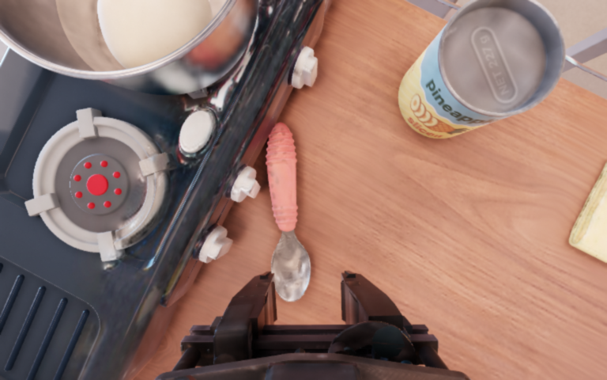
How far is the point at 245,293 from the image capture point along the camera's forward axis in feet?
0.350

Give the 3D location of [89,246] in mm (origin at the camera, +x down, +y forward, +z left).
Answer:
(34, 133, 129)

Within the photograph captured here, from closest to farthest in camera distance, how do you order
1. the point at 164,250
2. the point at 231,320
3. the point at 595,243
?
1. the point at 231,320
2. the point at 164,250
3. the point at 595,243

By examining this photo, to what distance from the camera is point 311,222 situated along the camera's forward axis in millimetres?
177

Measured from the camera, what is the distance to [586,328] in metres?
0.172

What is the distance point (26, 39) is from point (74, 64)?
0.047ft

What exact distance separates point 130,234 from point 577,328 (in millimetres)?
329

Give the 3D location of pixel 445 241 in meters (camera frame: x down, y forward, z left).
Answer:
(0.040, 0.174, -0.112)

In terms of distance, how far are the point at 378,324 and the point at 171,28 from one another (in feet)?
0.478

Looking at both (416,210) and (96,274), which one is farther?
(416,210)

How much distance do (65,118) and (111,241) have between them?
0.277 feet

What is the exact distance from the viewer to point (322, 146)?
0.176 m

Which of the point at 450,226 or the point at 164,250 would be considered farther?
the point at 450,226

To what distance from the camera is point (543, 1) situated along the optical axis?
2.827 ft

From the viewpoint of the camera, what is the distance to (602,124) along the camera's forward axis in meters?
0.170

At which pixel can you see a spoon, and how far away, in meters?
(291,280), 0.173 meters

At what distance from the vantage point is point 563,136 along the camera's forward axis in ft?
0.561

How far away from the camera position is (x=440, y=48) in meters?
0.118
